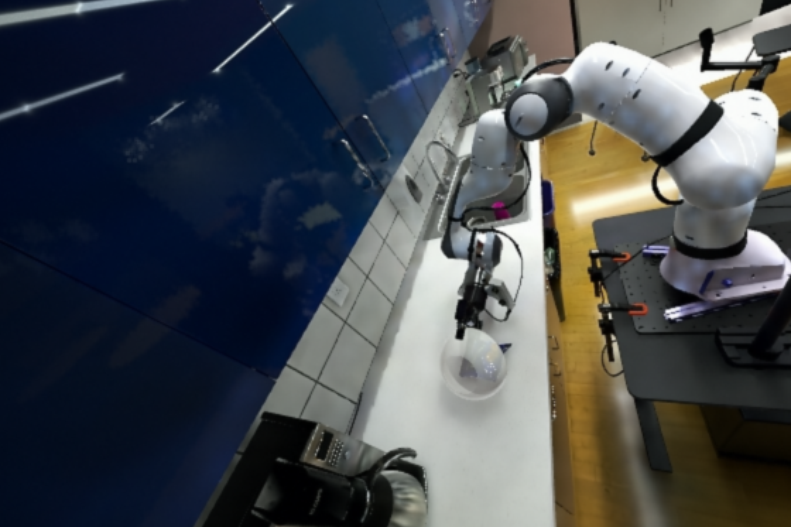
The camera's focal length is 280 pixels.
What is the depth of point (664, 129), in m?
0.46
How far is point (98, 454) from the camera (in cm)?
23.7
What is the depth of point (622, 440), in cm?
125.7
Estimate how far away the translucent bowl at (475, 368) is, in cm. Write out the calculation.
True span ≈ 18.1 cm
Opposite edges: (439, 363), (507, 363)
Span in pixels = 507 − 439 = 68 px
Depth = focal length × true span / span in pixels = 280 × 18.1 / 68 = 74.5 cm
